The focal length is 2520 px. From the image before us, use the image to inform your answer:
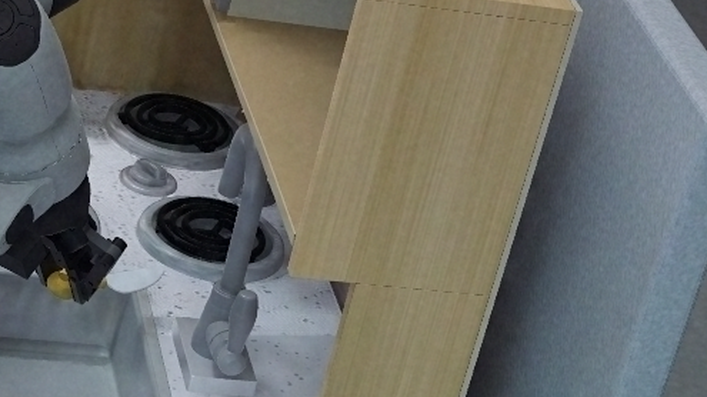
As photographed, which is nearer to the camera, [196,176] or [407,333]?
[407,333]

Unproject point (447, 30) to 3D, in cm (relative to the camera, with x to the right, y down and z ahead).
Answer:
(6.5, -11.7, 175.1)

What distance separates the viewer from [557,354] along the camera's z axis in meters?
1.960

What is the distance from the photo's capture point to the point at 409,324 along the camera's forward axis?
187.1 cm

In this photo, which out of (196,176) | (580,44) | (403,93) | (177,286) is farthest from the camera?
(196,176)

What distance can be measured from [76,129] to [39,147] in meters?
0.038

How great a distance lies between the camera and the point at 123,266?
86.95 inches

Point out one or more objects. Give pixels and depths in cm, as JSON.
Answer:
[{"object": "stove knob", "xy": [146, 174], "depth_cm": 234.0}, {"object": "tap spout", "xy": [246, 230], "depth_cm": 203.6}, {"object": "tap lever", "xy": [243, 329], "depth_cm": 201.9}]

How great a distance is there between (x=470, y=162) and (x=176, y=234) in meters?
0.503

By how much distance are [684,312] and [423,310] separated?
19.4 cm

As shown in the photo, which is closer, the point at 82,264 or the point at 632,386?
the point at 632,386

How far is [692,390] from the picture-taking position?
3480 millimetres

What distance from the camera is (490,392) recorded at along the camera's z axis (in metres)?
2.092

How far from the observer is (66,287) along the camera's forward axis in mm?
2043

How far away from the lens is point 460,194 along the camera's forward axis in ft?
5.978

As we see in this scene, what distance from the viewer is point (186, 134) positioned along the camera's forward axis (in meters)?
2.416

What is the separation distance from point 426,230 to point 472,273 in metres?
0.055

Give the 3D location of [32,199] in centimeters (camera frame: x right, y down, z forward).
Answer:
(-23.8, 0.1, 186.8)
